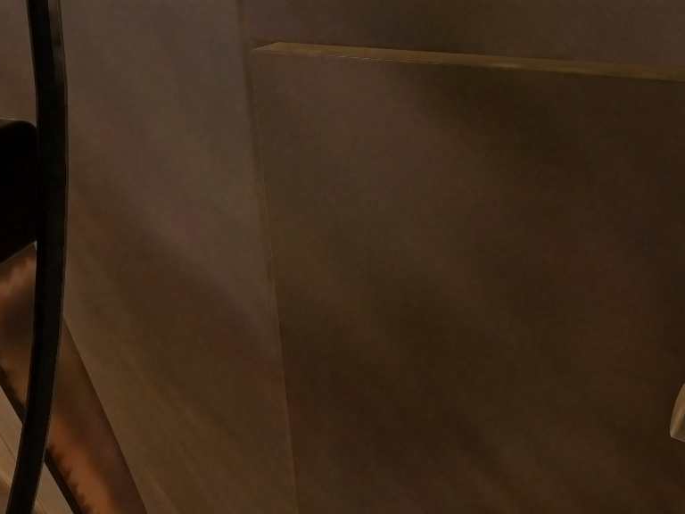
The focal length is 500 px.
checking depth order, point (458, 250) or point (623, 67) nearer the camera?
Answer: point (623, 67)
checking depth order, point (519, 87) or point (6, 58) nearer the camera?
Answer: point (519, 87)
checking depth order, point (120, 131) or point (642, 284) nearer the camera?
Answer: point (642, 284)
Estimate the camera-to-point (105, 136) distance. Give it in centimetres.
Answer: 16.9
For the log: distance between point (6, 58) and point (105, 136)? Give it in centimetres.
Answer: 5.2
